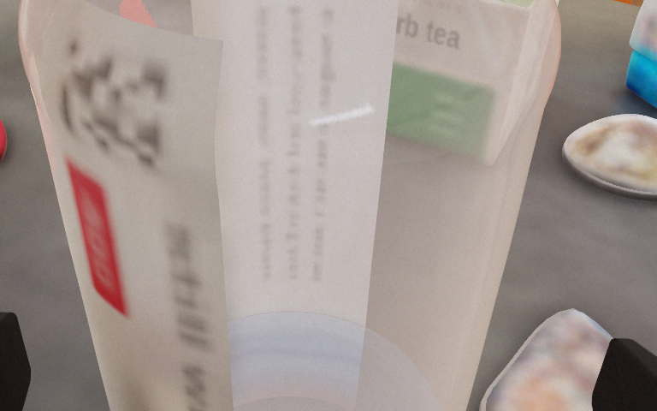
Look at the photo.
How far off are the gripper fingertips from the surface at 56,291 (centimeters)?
16.8
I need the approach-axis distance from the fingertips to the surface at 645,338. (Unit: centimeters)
10.2
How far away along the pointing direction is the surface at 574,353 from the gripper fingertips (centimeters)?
9.0
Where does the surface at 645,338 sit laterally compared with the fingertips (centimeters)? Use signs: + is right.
10.7
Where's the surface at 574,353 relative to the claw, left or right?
right
